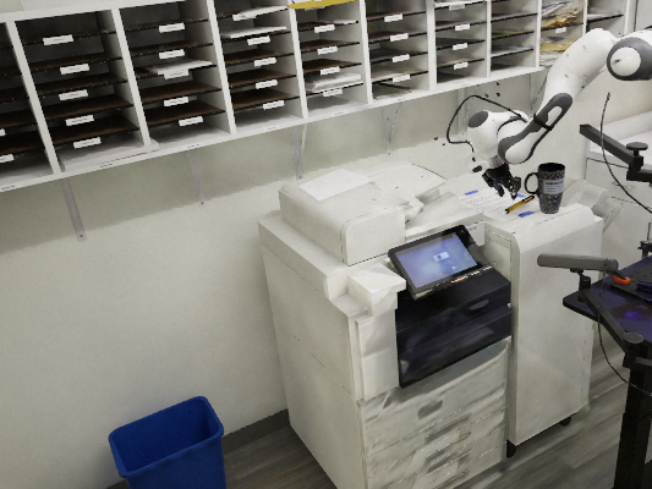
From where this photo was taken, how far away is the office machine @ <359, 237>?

1.76 m

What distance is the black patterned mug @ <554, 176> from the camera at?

1.94 m

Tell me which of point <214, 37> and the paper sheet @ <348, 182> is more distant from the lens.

the paper sheet @ <348, 182>

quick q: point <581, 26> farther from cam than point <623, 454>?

yes

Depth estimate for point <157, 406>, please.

2.34 m

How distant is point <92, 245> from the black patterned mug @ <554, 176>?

1.54 m

